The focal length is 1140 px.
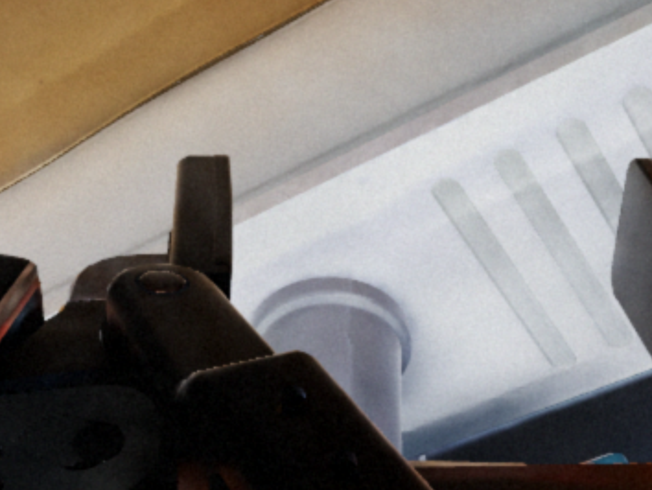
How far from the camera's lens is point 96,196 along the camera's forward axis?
0.385 m

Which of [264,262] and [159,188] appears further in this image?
[159,188]

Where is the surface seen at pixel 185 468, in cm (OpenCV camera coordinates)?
(-1.3, 2.0, 10.1)

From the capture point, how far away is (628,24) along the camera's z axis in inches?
11.41

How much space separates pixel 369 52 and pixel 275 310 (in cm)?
8.5

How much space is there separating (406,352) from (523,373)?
44 millimetres

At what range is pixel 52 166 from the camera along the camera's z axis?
420 mm

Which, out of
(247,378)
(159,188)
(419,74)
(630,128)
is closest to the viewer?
(247,378)

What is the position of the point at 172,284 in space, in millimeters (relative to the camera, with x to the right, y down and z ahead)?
(-16, 4, 117)

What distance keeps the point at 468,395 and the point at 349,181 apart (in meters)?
0.095

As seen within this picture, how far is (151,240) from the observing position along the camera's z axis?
0.345m

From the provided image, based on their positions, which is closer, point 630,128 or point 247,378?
point 247,378

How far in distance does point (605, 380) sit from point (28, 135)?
21.9 cm

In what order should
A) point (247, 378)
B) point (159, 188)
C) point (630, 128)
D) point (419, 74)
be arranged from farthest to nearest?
point (159, 188)
point (419, 74)
point (630, 128)
point (247, 378)

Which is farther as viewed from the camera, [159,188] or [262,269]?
[159,188]

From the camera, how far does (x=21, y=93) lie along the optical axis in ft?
1.318

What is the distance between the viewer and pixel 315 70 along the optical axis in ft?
1.186

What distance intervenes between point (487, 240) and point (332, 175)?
1.98 inches

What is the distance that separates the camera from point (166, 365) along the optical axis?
4.11 inches

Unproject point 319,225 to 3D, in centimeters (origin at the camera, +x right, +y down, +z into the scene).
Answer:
(-0.2, -0.6, 32.5)

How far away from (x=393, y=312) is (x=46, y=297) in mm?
109

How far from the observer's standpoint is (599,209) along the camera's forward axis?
32.4cm

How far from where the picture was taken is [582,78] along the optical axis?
0.295m
